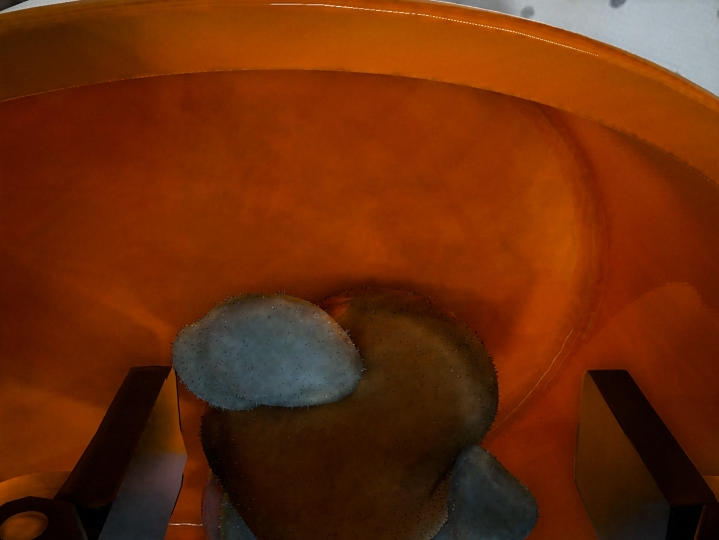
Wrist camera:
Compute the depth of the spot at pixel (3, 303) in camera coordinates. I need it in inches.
about 4.8 inches
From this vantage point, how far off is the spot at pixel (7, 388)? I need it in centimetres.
about 13.6 centimetres
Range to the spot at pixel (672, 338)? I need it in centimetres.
about 12.8 centimetres
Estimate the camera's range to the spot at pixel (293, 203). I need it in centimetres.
about 11.8 centimetres
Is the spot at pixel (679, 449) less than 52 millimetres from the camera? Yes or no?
no
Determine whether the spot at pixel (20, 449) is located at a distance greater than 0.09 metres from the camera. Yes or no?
yes
